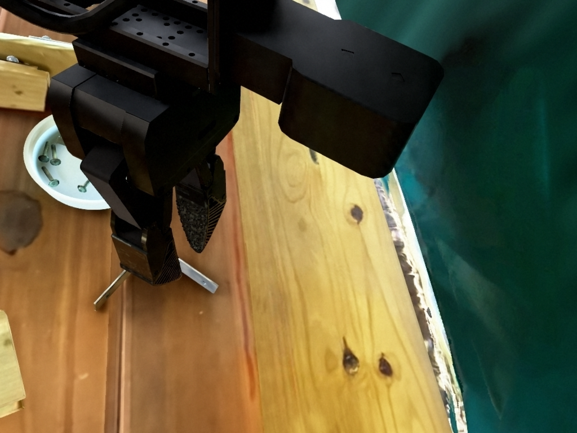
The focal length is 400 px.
If I drew a straight line from point (63, 150) to the metal angle bracket at (193, 275), how long would it be? Roughly is fine.
16 centimeters

what depth is the metal angle bracket at (193, 275) at
Roughly is fine.
34 centimeters

how far is it point (88, 46) to point (194, 241)
Roughly is fine.
18 centimeters

